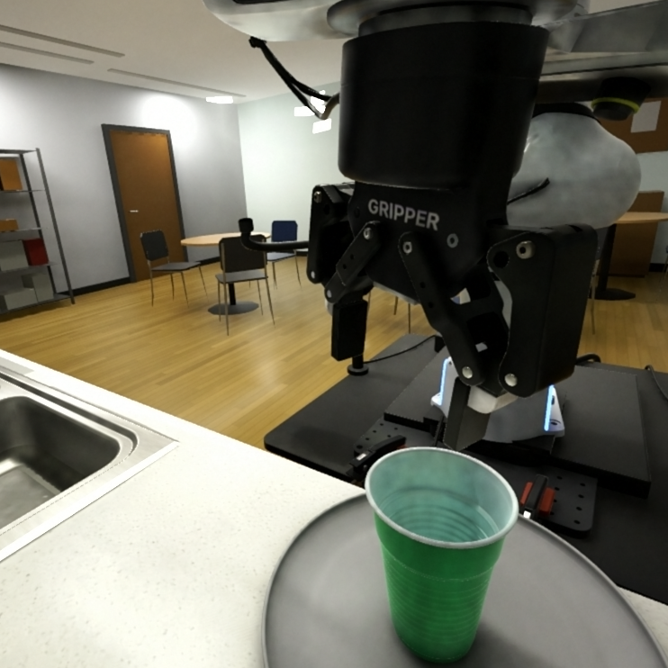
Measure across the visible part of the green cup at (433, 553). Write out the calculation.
Real size ≈ 7.9 cm
Endpoints: (383, 564), (504, 539)
Size in the image = √((504 - 383)² + (564 - 539)²) = 124 px
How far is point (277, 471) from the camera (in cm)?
49.5
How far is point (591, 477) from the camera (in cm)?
54.9
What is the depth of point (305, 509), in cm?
43.4
